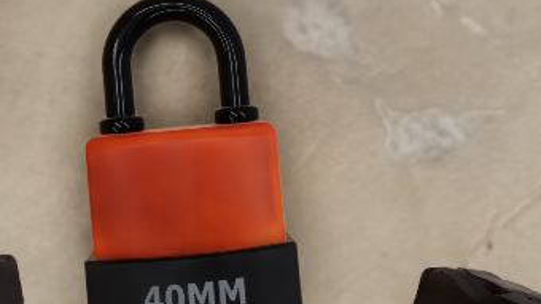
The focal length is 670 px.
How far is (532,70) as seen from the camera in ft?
0.56

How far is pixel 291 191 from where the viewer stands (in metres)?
0.17

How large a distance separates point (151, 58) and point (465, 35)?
75 mm

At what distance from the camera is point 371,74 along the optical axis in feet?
0.54

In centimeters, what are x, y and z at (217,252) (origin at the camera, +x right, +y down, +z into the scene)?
(-1.1, 2.1, 14.2)

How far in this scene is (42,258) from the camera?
0.529ft

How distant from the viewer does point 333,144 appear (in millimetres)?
166

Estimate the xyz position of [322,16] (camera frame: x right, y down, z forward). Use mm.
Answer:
(12, -32, 161)

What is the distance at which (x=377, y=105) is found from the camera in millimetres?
166

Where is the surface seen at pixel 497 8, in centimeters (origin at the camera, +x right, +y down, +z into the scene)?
(5.4, -3.5, 16.6)

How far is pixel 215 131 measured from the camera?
142mm

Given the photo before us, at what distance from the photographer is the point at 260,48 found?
6.30 inches

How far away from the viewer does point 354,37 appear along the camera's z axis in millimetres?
163
